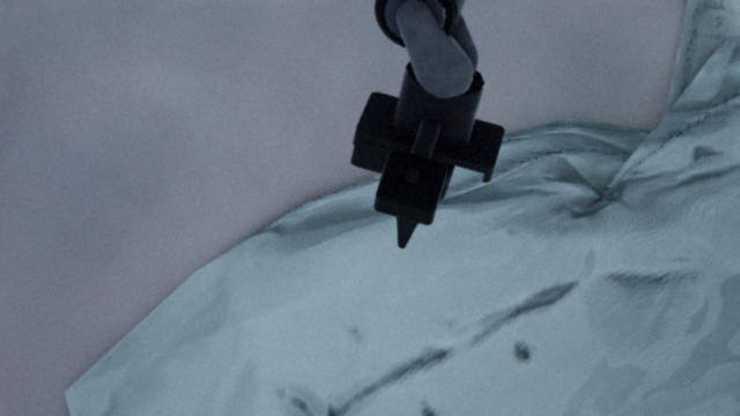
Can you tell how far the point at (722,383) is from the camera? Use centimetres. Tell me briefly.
It's about 149 centimeters away.
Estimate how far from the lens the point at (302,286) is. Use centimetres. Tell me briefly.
About 154 centimeters.
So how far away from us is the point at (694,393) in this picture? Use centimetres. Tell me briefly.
Maybe 149 centimeters.
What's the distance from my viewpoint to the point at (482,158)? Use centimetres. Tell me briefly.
Its depth is about 136 centimeters.
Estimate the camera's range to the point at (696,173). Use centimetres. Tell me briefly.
That's 151 centimeters.
